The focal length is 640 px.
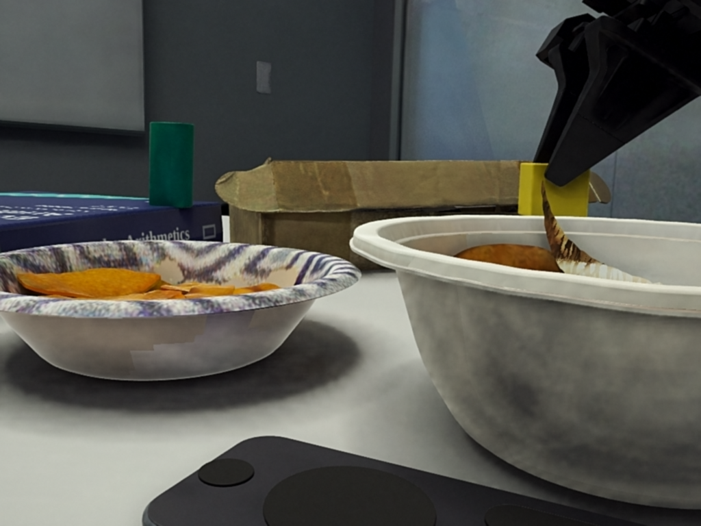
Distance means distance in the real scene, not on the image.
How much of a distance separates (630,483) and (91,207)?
0.37 meters

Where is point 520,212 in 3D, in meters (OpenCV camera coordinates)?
(0.093, -0.028, 0.353)

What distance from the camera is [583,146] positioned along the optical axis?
0.32m

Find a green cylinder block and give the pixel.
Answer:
(167,155)

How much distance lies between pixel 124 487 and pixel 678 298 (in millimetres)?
125

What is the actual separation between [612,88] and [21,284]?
278 millimetres

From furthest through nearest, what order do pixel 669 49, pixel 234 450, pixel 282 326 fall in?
pixel 669 49, pixel 282 326, pixel 234 450

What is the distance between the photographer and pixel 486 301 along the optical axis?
0.442 feet

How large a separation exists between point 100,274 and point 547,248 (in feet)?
0.62

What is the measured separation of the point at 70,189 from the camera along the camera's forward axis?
204.7cm

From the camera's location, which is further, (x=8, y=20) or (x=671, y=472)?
(x=8, y=20)

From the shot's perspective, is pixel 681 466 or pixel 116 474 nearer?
pixel 681 466

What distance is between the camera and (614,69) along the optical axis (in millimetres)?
300

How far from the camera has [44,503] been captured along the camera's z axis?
0.14m

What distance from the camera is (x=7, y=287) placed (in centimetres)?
24.9

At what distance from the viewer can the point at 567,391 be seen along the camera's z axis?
13.0 centimetres

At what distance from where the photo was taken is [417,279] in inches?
6.07

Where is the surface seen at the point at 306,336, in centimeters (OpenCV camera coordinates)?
(-1.9, 3.2, 28.3)
